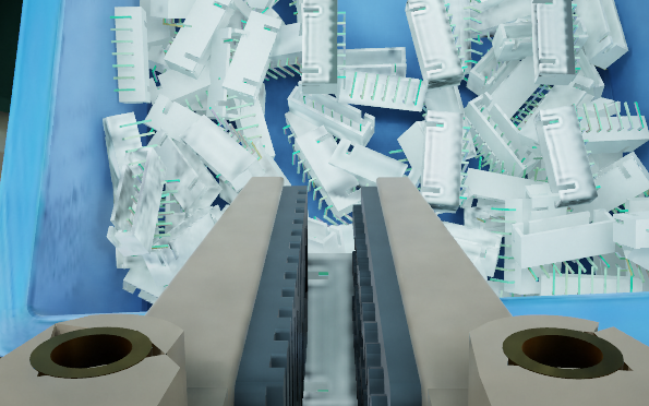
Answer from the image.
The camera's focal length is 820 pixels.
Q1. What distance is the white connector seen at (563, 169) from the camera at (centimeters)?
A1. Roughly 16.5 centimeters from the viewpoint.

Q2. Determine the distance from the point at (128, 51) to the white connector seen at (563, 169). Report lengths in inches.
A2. Roughly 3.7 inches.

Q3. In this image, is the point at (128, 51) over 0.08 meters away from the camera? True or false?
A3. True.

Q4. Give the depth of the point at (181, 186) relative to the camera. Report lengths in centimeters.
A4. Roughly 17.7 centimeters from the viewpoint.

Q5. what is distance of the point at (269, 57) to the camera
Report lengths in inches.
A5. 7.4 inches, roughly.

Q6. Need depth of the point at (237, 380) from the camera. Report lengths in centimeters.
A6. 5.2 centimeters or so.

